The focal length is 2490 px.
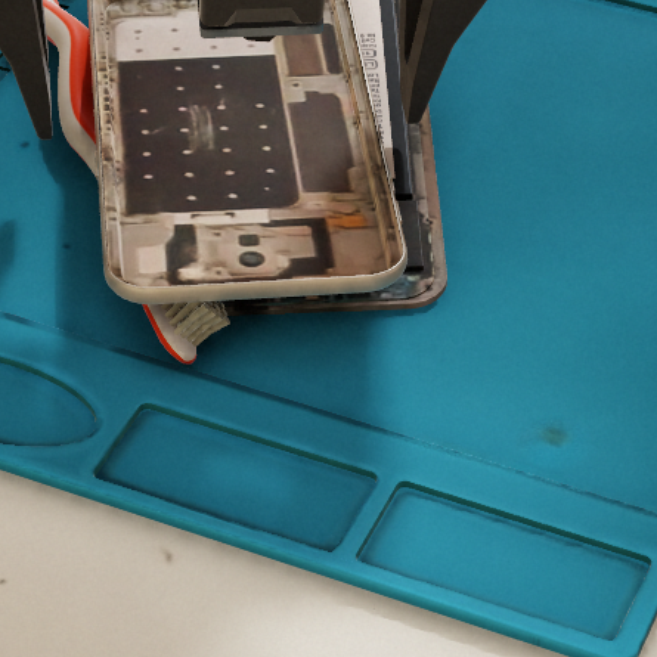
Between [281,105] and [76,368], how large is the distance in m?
0.100

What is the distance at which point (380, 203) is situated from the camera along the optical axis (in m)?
0.605

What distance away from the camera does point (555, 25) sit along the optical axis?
68.8cm

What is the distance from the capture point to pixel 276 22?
1.651 ft

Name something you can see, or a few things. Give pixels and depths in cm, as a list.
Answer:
- phone back cover (260, 197): 61.2 cm

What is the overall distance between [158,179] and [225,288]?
55 mm

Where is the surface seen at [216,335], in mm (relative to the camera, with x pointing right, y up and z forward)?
(-27, -2, 598)

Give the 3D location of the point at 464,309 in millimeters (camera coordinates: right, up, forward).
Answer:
(33, 5, 604)

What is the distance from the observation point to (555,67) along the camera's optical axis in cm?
67.4

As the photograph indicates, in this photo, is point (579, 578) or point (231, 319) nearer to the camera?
point (579, 578)

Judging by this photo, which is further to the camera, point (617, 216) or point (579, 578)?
point (617, 216)

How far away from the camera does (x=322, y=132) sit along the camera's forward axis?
2.083 ft

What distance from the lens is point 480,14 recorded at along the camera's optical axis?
0.693 metres

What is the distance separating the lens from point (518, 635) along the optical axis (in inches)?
20.77

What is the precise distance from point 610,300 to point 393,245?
0.186ft

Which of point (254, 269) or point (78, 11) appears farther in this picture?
point (78, 11)

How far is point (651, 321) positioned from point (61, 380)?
0.465ft

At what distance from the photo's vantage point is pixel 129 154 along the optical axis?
62.6 cm
